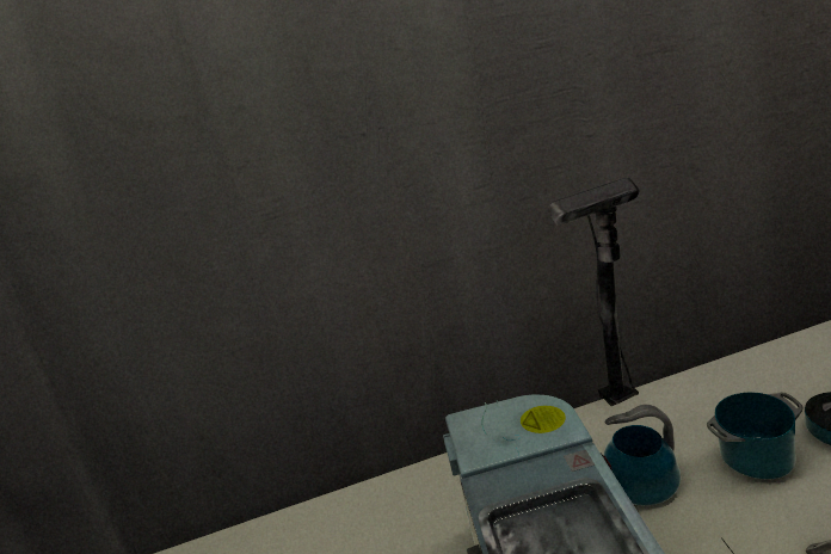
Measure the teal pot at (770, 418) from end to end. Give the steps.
True size ≈ 13.4 cm
Edges: (746, 476), (758, 392)
Size in the image = √((758 - 746)² + (476 - 392)²) = 85 px
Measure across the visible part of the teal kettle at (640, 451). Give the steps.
True size ≈ 14.2 cm
Edges: (633, 408), (649, 504)
Size in the image = √((649 - 633)² + (504 - 408)²) = 97 px
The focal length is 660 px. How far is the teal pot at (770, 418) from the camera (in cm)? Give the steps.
Distance = focal length · true size / size in the image = 660 · 13.4 / 85 = 104.0 cm
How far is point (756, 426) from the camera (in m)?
1.079
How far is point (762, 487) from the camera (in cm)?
98.4
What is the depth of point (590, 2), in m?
1.285
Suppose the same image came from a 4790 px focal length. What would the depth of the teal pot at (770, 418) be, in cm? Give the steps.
Distance = focal length · true size / size in the image = 4790 · 13.4 / 85 = 755.1 cm
